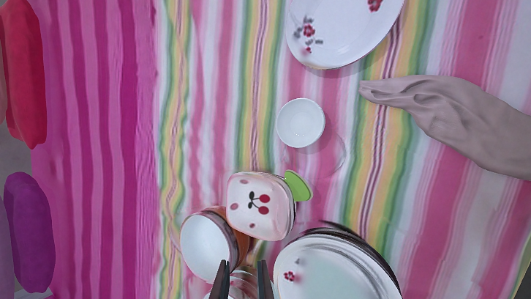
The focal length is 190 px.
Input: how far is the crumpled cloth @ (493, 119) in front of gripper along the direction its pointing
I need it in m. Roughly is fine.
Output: 0.07 metres or so.
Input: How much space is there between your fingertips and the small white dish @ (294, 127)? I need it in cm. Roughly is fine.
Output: It measures 24 centimetres.
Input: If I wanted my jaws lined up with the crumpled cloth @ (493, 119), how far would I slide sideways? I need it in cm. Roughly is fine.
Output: Approximately 27 centimetres right.
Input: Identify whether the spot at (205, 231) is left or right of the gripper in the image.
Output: Left for the spot at (205, 231).
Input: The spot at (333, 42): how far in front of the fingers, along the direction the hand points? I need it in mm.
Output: Something like 174 millimetres.
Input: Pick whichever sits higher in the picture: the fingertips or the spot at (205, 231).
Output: The spot at (205, 231) is higher in the picture.
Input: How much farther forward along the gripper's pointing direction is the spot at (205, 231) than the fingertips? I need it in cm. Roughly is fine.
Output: Looks like 26 centimetres.
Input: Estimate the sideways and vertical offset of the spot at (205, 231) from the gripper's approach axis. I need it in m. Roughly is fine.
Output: You'd move 0.09 metres left and 0.10 metres down.
